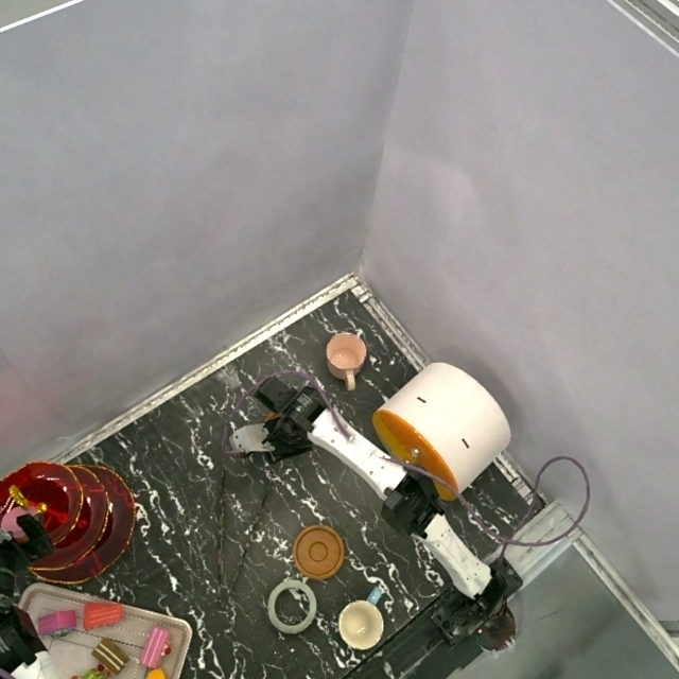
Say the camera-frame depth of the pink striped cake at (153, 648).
Approximately 1.14m.
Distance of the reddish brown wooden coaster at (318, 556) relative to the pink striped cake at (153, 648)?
About 0.36m.
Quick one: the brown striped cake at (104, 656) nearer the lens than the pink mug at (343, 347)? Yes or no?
yes
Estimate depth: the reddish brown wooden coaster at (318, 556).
1.25m or so.
